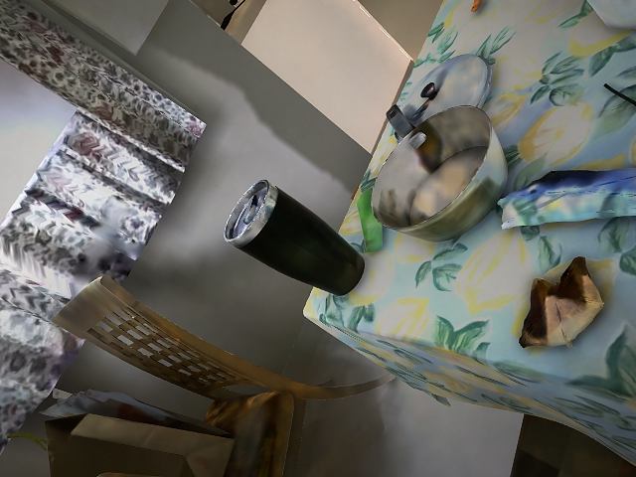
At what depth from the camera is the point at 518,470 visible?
2.029ft

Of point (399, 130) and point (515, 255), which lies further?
point (399, 130)

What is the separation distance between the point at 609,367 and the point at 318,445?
144.0 centimetres

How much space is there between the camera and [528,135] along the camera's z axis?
1.606ft

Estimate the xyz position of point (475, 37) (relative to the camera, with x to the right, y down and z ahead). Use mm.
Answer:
(237, -303, 677)

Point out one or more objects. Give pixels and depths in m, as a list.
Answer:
- chair [276, 430]: 1.096 m
- blue packet [612, 193]: 0.364 m
- saucepan [407, 190]: 0.585 m
- black tumbler [307, 254]: 0.533 m
- jagged brown scrap [563, 316]: 0.344 m

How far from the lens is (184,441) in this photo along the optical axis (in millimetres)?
1097

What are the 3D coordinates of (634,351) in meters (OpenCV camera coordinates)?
(0.217, 0.077, 0.308)

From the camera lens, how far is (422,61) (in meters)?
0.77

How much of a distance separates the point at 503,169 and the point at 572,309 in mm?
178

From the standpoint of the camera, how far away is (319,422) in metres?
1.64

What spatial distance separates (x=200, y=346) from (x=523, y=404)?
0.73 metres

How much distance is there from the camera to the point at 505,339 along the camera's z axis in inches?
15.21

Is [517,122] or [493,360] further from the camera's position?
[517,122]

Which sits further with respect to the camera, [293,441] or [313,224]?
[293,441]

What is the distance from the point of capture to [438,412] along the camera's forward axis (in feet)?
4.23

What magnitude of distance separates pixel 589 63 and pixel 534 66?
2.93 inches

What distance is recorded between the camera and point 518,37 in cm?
59.5
